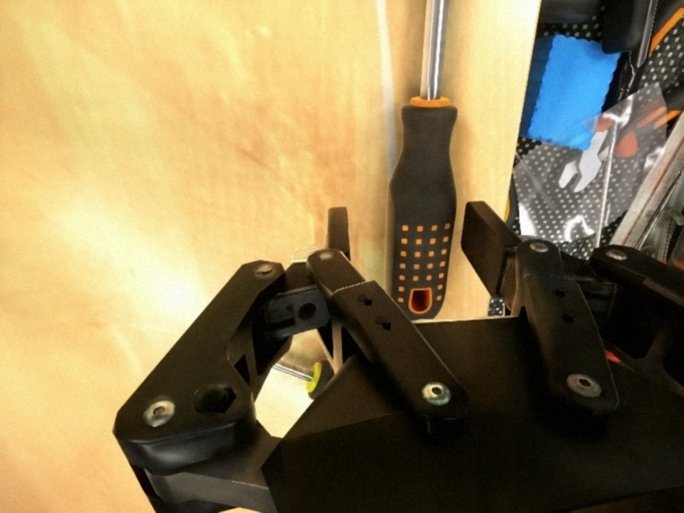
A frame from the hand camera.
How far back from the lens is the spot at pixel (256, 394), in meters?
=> 0.103 m
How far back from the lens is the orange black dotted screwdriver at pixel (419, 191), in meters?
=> 0.158 m
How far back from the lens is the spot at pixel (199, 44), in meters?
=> 0.156 m
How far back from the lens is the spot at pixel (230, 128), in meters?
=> 0.173 m
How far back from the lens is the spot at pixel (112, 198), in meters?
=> 0.188 m
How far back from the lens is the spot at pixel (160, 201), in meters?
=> 0.189 m
